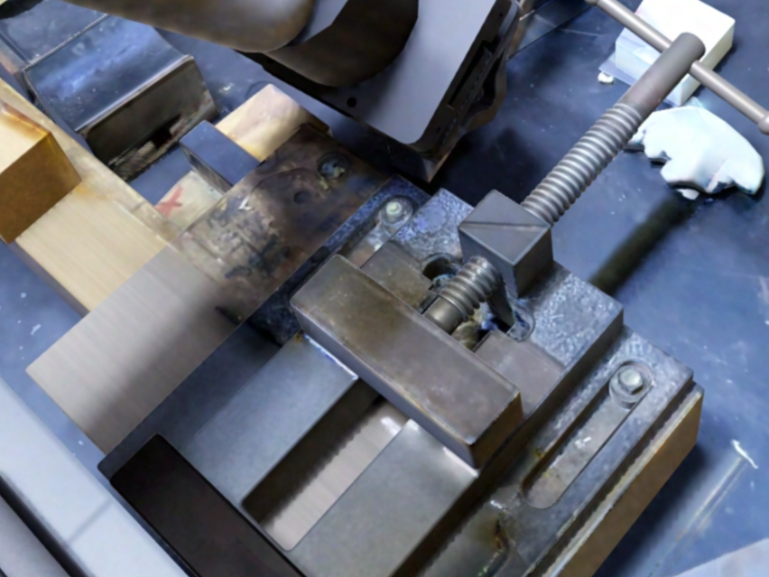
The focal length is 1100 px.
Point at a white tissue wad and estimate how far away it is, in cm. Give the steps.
Location: (712, 159)
Edges: (677, 184), (726, 123)
Size in pixels = √((726 - 677)² + (184 - 123)²) = 78 px
Real size ≈ 3.5 cm
Distance = focal length × real size / size in pixels = 1100 × 3.5 / 78 = 49.4 cm
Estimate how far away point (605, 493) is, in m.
0.348
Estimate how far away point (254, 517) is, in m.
0.356
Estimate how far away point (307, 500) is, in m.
0.363
